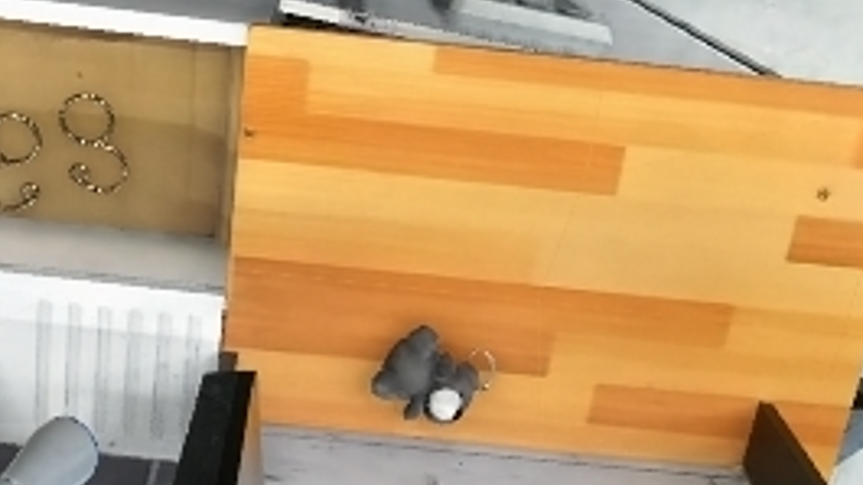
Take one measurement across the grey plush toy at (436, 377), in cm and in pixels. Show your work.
Physical span ≈ 5.7 cm
Edge pixels: (394, 345), (468, 403)
Span in pixels = √((468 − 394)² + (403 − 345)²) = 94 px
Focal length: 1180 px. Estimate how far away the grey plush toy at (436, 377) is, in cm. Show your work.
Distance from the camera = focal length × physical span / span in pixels = 1180 × 5.7 / 94 = 71.6 cm
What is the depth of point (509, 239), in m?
0.70
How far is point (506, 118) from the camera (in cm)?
67.4
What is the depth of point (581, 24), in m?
0.77
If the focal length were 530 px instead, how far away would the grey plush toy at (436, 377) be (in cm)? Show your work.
Distance from the camera = focal length × physical span / span in pixels = 530 × 5.7 / 94 = 32.1 cm
